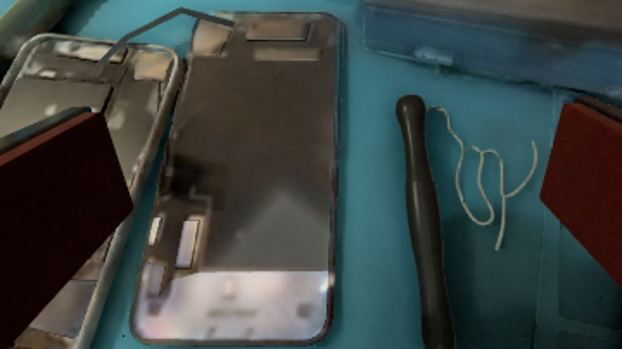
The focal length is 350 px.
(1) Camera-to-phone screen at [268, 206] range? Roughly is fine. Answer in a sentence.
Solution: Its depth is about 6 inches.
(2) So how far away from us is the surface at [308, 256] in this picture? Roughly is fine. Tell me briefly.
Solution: Somewhere near 6 inches.
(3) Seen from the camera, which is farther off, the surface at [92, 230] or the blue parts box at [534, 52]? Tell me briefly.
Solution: The blue parts box at [534, 52], I'd say.
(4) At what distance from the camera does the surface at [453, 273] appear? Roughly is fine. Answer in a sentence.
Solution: The depth is 6 inches.
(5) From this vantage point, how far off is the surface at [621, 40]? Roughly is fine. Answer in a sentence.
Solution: It's 5 inches away.
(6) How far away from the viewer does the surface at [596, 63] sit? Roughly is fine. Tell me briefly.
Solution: 5 inches, roughly.
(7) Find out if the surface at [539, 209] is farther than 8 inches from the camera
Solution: No
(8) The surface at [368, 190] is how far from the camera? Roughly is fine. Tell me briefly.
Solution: Approximately 6 inches.
